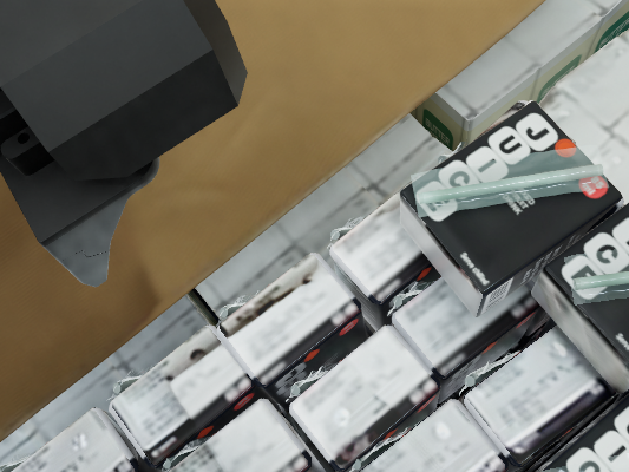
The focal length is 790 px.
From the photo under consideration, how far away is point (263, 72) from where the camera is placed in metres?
0.376

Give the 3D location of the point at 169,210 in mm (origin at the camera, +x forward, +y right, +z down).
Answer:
(371, -68, -12)

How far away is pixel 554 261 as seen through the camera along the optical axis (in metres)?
0.261

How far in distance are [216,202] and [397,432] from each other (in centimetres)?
14.4

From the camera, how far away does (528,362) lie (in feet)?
0.933

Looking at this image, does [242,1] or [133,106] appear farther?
[242,1]

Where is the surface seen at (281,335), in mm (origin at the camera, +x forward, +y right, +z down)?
(298, -12, 38)

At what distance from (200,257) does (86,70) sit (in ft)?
0.811

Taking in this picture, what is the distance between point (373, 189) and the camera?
0.454 metres

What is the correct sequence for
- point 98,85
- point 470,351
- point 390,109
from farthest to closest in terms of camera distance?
1. point 390,109
2. point 470,351
3. point 98,85

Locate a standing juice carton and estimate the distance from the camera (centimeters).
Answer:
[378,410], 28.5 centimeters

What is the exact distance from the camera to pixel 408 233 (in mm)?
300

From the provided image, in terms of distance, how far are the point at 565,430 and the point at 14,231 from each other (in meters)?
0.246

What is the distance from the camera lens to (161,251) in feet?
1.223

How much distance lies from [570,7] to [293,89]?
0.681ft

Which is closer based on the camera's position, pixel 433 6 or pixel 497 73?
pixel 433 6

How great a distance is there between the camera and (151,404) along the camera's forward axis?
0.295 metres

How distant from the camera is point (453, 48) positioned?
400mm
